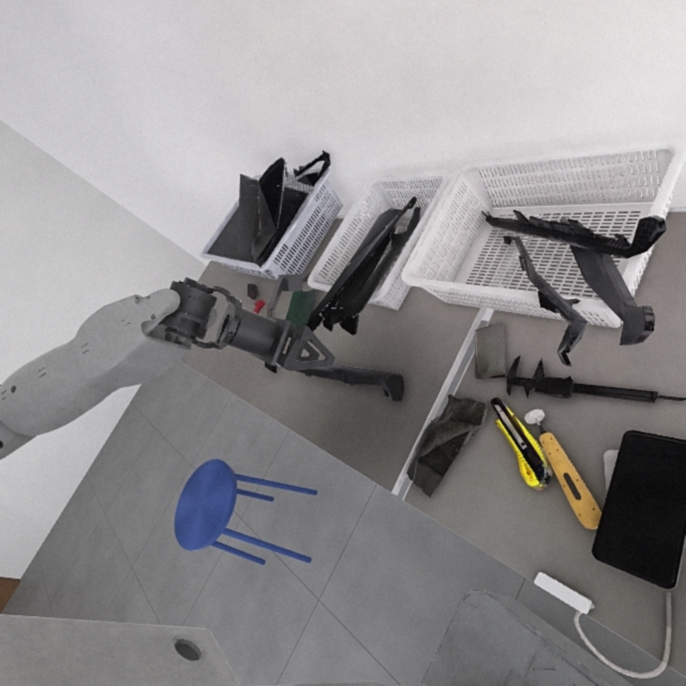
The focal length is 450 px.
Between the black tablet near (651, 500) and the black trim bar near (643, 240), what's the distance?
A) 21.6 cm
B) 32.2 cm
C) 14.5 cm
B) 32.2 cm
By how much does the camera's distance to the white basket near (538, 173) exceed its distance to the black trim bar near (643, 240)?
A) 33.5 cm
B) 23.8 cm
B) 23.8 cm
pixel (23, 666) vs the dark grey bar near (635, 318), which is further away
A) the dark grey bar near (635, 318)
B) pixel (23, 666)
A) the dark grey bar near (635, 318)
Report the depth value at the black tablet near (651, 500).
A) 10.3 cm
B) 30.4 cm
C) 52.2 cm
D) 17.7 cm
C) 52.2 cm
